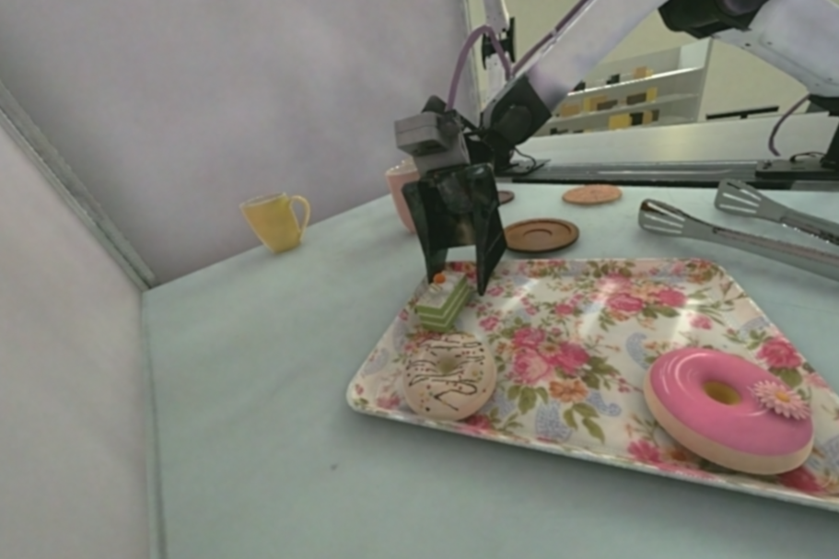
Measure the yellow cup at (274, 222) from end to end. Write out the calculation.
Actual size ~ 10.9 cm
Edges: (254, 231), (309, 209)
Size in pixels = sqrt((309 - 254)**2 + (231 - 209)**2) = 59 px
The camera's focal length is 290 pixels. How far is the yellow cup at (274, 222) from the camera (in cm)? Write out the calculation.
Distance from the camera = focal length * actual size / size in pixels = 290 * 10.9 / 59 = 53.6 cm
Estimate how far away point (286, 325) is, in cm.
35.1
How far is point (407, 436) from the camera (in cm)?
20.1
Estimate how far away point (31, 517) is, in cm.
12.2
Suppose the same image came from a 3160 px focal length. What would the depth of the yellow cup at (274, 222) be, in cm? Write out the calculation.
Distance from the camera = focal length * actual size / size in pixels = 3160 * 10.9 / 59 = 583.8 cm
